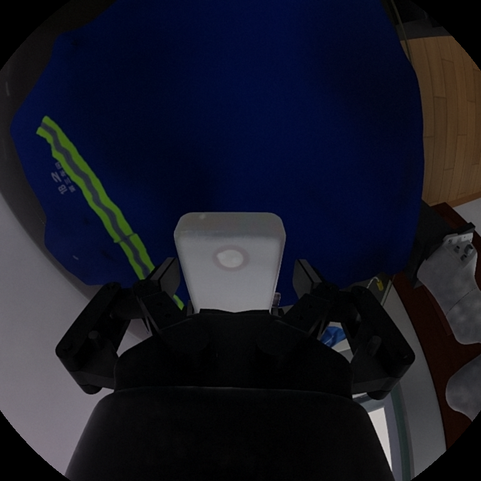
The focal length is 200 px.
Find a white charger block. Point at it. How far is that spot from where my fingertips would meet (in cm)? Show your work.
Where the fingertips would meet: pixel (236, 267), depth ≈ 15.2 cm
White charger block: pixel (248, 243), depth ≈ 12.4 cm
Forward = object depth - fingertip depth = 12.4 - 15.2 = -2.8 cm
Right of the fingertips ≈ 0.8 cm
Down from the fingertips ≈ -1.9 cm
Straight-line distance = √(forward² + right² + down²) = √((-2.8)² + 0.8² + (-1.9)²) = 3.5 cm
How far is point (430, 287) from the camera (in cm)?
33.3
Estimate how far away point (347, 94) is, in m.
0.176
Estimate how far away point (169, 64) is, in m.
0.156
